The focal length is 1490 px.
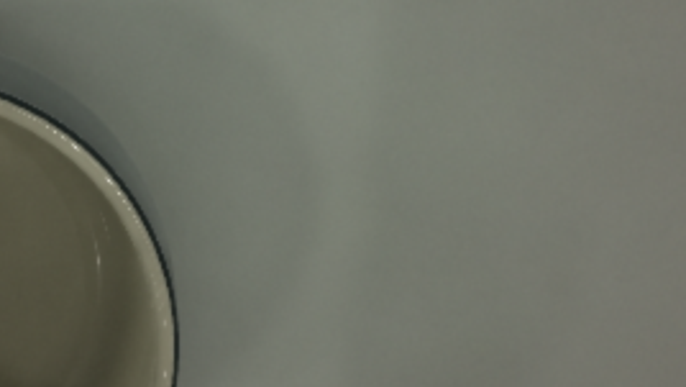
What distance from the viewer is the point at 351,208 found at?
31.4cm

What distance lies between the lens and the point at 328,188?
31.3cm

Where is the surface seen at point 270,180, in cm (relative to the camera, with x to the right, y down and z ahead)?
(-1.5, -0.3, 30.9)

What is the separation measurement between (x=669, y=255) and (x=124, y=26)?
0.129m

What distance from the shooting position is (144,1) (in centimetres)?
30.0

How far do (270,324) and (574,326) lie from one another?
67 mm

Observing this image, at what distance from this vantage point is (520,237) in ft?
1.066

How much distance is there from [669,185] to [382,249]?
6.6cm

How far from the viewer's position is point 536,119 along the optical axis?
0.324m

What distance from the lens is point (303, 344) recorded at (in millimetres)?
314

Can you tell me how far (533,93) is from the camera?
324mm

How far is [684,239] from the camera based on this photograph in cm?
33.5

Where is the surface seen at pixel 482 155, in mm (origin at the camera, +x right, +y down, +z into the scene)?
(29, -8, 321)

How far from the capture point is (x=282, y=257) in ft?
1.021

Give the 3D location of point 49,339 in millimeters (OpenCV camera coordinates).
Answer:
(-58, 29, 293)
